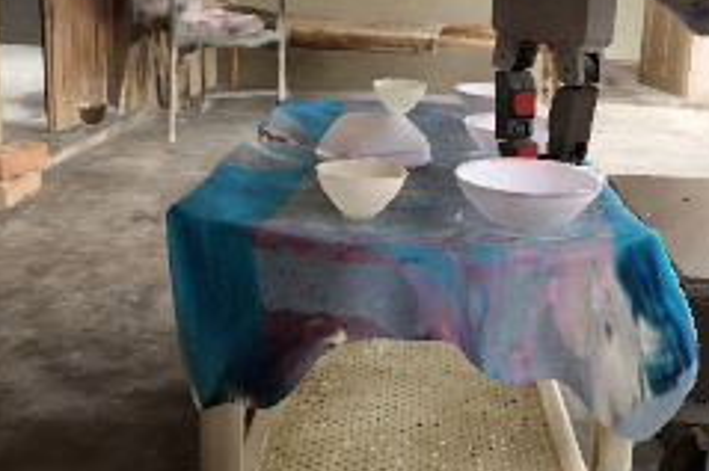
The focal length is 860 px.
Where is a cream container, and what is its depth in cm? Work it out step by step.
Position in the image: (342, 182)
Edge pixels: (323, 189), (397, 189)
Size in the image = 397 - 323 = 74 px
Actual size ≈ 7.7 cm
Depth = focal length · actual size / size in the image = 860 · 7.7 / 74 = 89.5 cm
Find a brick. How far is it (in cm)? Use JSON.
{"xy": [10, 152], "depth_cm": 250.4}
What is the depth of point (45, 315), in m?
1.768
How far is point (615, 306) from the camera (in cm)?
85.1
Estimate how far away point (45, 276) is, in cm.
197.3
